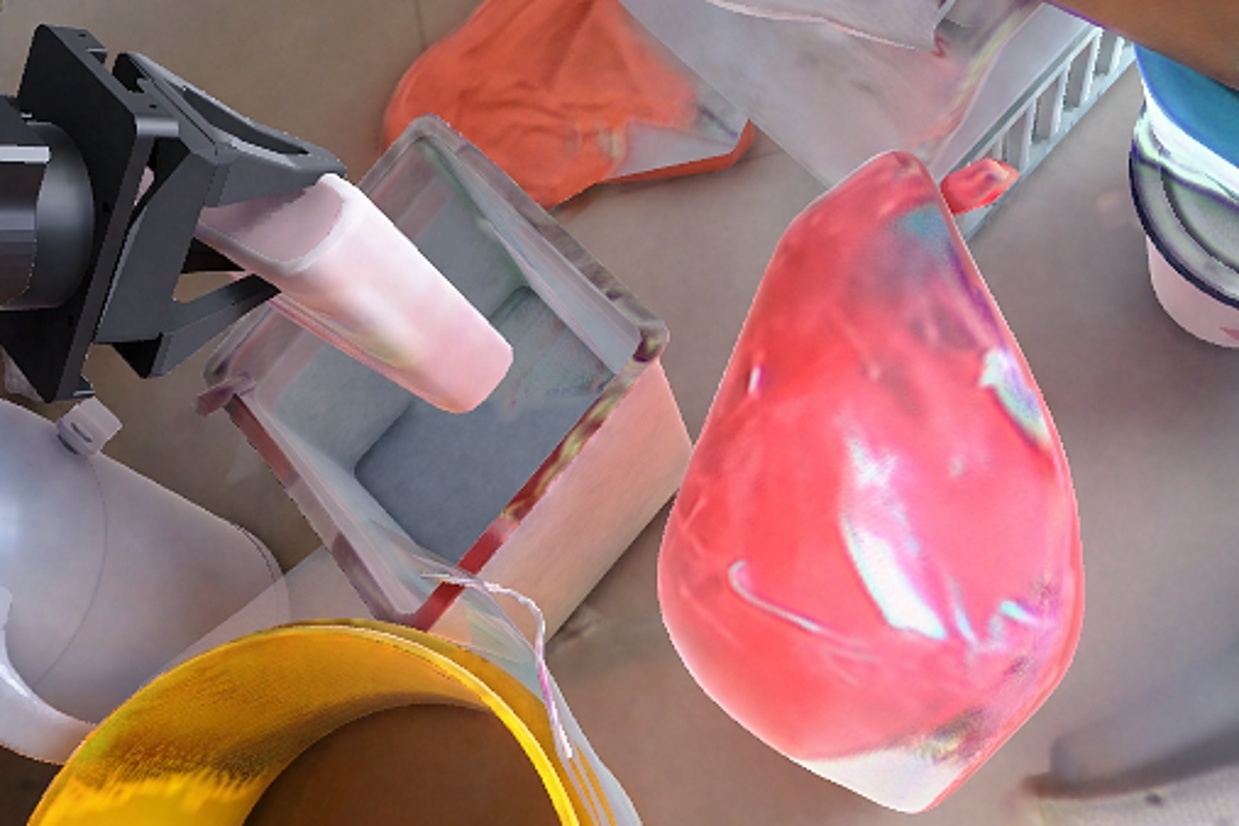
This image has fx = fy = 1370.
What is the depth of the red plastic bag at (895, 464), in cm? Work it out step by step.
True span ≈ 17.7 cm
Edge pixels: (716, 392), (1080, 538)
Span in pixels = √((1080 − 716)² + (538 − 392)²) = 392 px
Depth = focal length × true span / span in pixels = 1370 × 17.7 / 392 = 61.9 cm
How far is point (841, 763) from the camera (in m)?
0.61
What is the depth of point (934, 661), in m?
0.56
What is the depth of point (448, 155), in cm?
76.6
